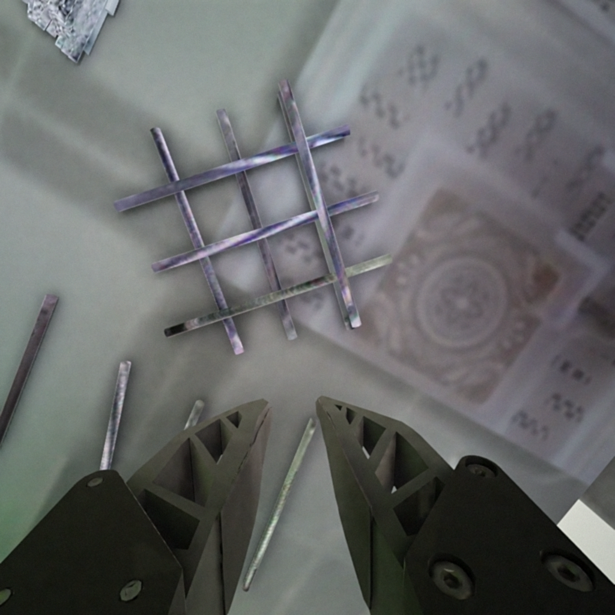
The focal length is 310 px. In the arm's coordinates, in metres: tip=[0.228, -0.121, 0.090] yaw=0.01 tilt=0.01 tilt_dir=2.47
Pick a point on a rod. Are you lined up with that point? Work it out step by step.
Rod: at (298, 456)
Spot straight below the gripper: (294, 367)
Gap right in the image ≈ 0.001 m
Gap up in the image ≈ -0.050 m
Image right, in the arm's axes = (cos(yaw), sin(yaw)) = (cos(0.01), sin(0.01)) = (1.000, 0.010)
Image up, in the arm's axes = (-sin(yaw), cos(yaw)) = (-0.010, 1.000)
Move = gap right × image right + gap up × image up = 0.001 × (1.000, 0.010) + (-0.050) × (-0.010, 1.000) = (0.002, -0.050) m
Goal = tip + move = (0.228, -0.121) + (0.002, -0.050) = (0.230, -0.171) m
Distance to move = √(0.002² + (-0.050)²) = 0.050 m
Lined up (within 0.02 m)? 0.050 ≥ 0.02, so no
